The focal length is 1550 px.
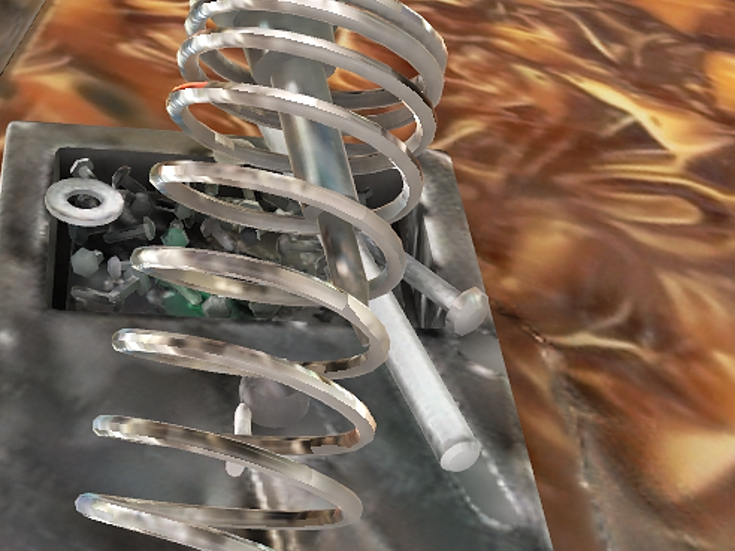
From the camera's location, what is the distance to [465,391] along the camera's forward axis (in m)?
0.238

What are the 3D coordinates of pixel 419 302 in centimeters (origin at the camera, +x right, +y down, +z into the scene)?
(0.9, 0.5, 26.8)

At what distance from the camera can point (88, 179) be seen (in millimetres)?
253

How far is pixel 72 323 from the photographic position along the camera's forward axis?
0.773 feet

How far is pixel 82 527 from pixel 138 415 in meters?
0.023

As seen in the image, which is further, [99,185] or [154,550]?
[99,185]

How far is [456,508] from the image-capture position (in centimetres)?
21.9

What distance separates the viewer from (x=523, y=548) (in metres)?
0.215

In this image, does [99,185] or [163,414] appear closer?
[163,414]

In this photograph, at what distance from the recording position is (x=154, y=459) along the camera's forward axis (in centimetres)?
21.7

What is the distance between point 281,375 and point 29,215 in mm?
101

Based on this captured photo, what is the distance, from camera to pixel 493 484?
224 millimetres

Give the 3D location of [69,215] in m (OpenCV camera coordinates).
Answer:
(-0.047, -0.009, 0.245)

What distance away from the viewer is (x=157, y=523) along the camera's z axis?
0.533ft

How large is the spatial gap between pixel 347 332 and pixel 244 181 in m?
0.077

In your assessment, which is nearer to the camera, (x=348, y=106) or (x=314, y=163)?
(x=314, y=163)

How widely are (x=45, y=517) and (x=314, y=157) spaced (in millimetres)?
62
